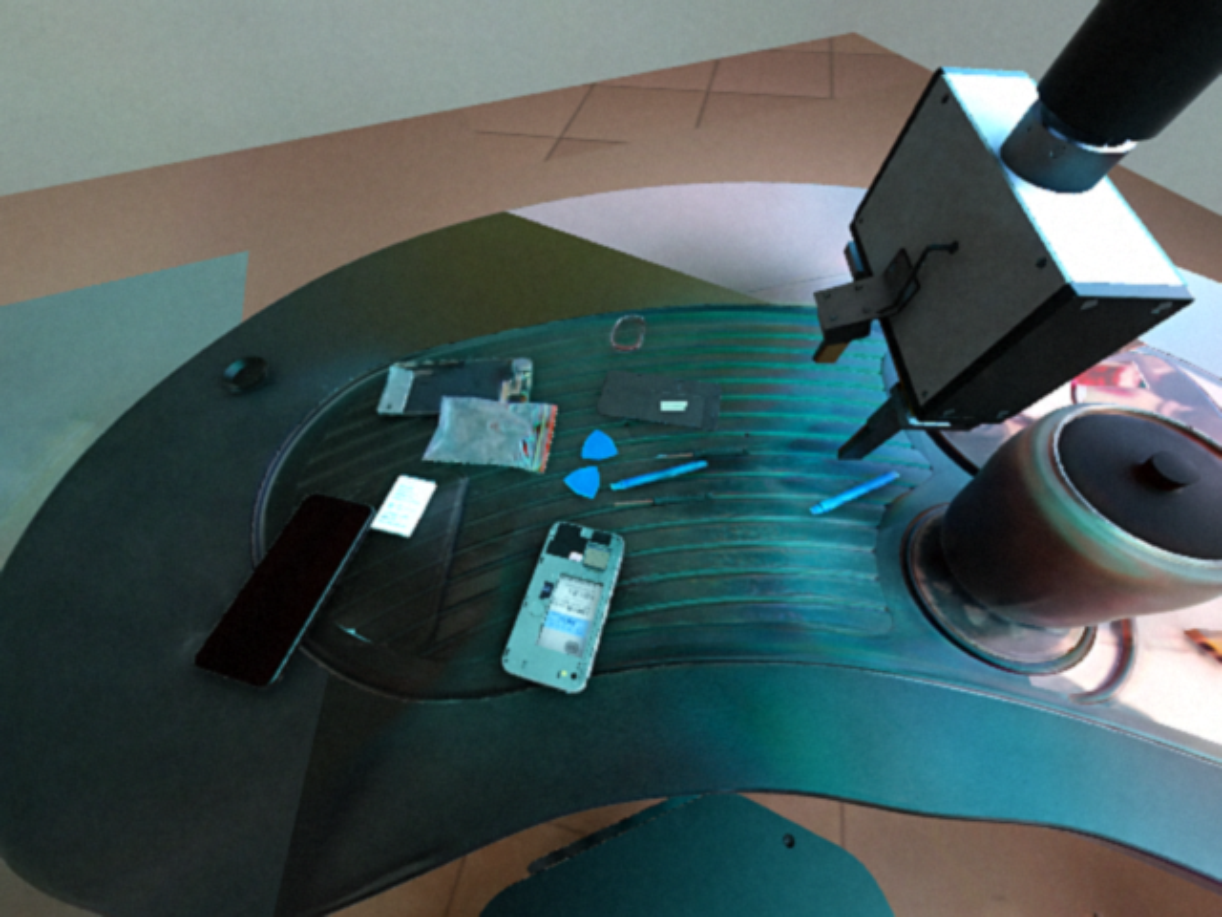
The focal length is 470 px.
- Planning a pinch grasp on the silver open phone at [581, 598]: how wide is it? In centimeters, please. Round it. Reply in plain English.
- roughly 6 centimetres
- How much does the silver open phone at [581, 598] measure along its longest side? In centimeters, please. Round it. Reply in plain English.
- I make the silver open phone at [581, 598] about 11 centimetres.
- Distance from the dark lidded container at [1022, 503] to the clear zip bag at [516, 428]? In centimeters, please. Round it. Reply in plain English.
- About 36 centimetres apart.
- Tell me the distance between the camera and the clear zip bag. In centimeters, please. Round it. Reply in plain English.
- Close to 42 centimetres.
- Tell which is farther away: the grey back cover or the black phone at [249, 639]. Reply in plain English.
- The more distant is the grey back cover.
- At what distance from the camera does the dark lidded container at [1022, 503] appear? In centimeters, please. Round it. Reply in plain English.
- 27 centimetres, roughly.
- From this vantage point, how far off is the silver open phone at [581, 598]? In centimeters, please. Round it. Reply in plain English.
- 34 centimetres from the camera.
